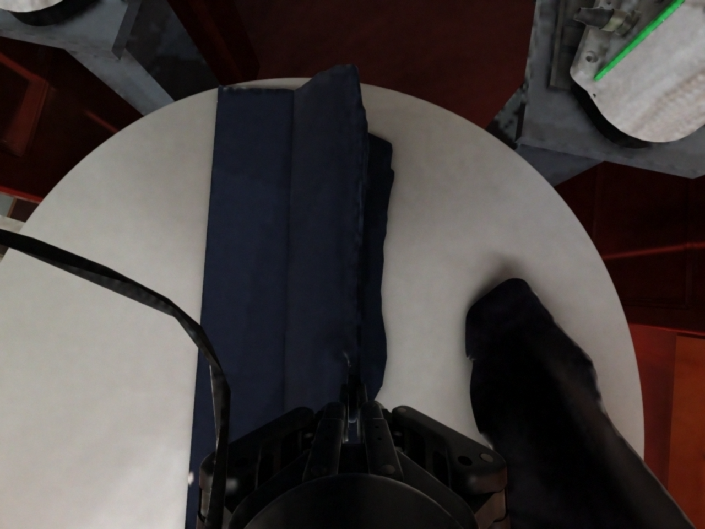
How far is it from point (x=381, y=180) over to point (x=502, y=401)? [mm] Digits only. 269
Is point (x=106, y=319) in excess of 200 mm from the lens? yes
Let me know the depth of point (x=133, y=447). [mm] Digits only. 267
